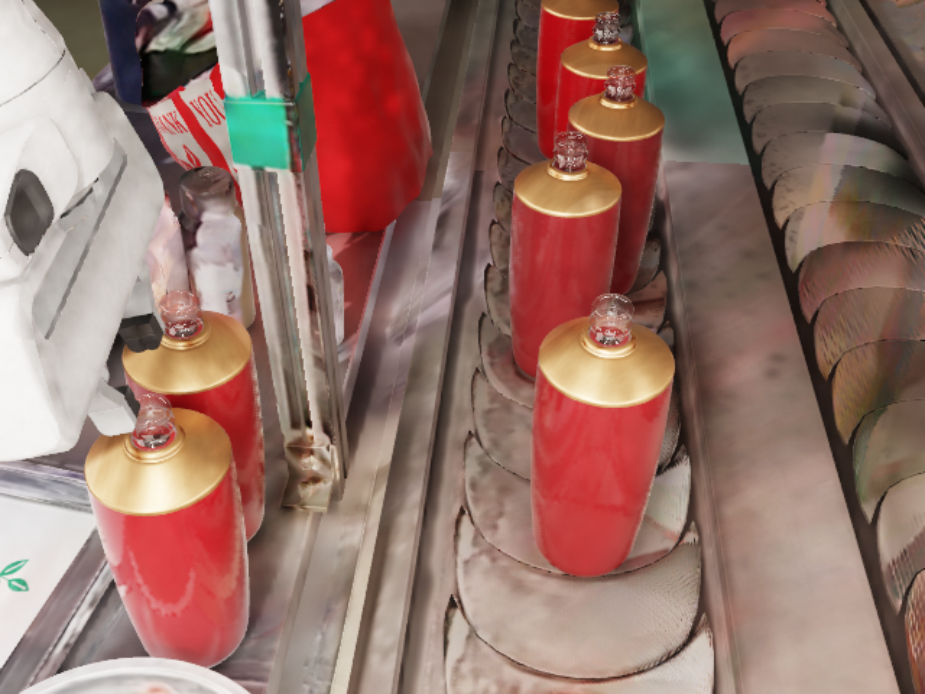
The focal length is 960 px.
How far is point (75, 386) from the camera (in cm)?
39.5
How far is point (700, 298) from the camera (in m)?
0.863
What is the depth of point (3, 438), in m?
0.376
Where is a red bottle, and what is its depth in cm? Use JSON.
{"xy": [547, 294], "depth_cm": 72.2}
